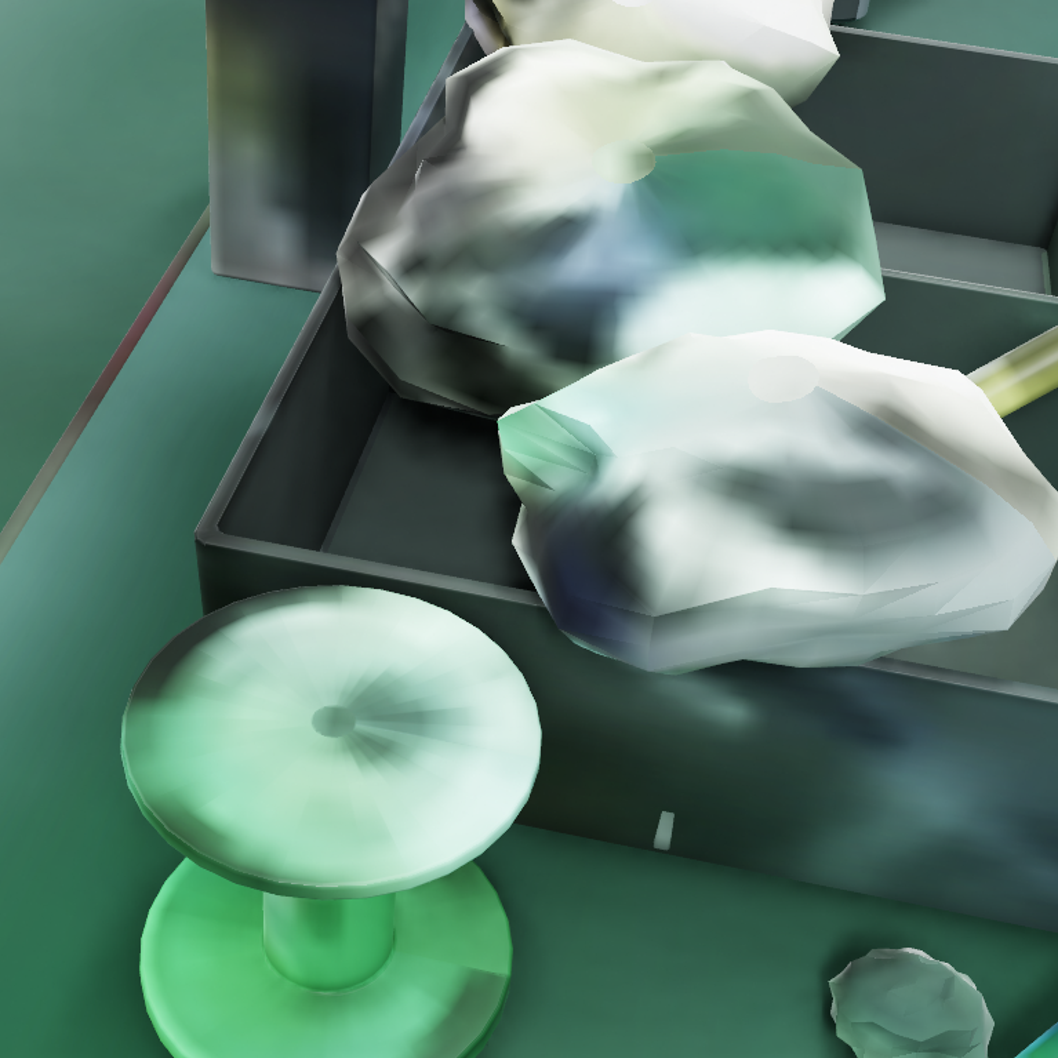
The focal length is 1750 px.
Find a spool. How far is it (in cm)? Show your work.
Position in the image: (331, 822)
Opposite edges: (150, 822), (513, 822)
Span in pixels = 513 - 150 = 363 px
Actual span ≈ 5.8 cm
Depth = focal length · actual span / span in pixels = 1750 · 5.8 / 363 = 28.0 cm
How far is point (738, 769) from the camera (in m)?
0.34
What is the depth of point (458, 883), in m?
0.35
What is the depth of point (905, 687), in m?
0.32
